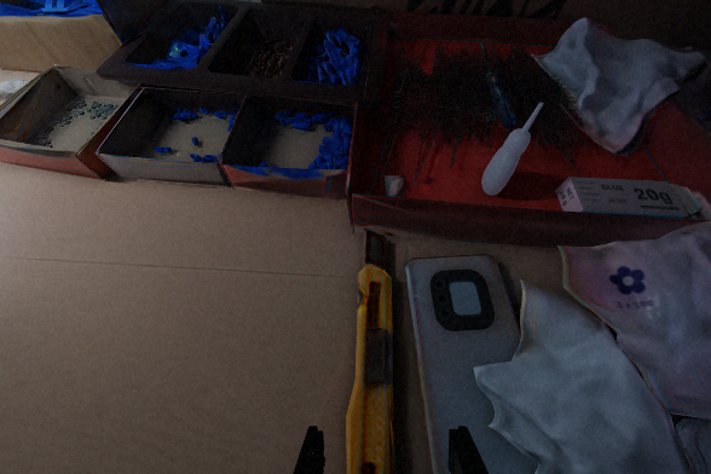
- What is the up/down distance the TCP must travel in the tool frame to align with pixel [288, 192]?
- 9.1 centimetres up
- Hey, is the white cloth located at [626, 85] within 20 centimetres of your fingertips right now? Write 1 for yes and 0 for no.
- 0
- Quick check: fingertips to pixel [597, 462], along the approach axis, how far?
- About 2.4 centimetres
- Which one is closer to the fingertips here, the crumpled white sheet located at [555, 371] or pixel [475, 386]?
- Pixel [475, 386]
- For the next grasp on pixel [288, 192], shift left or shift right?
- Left
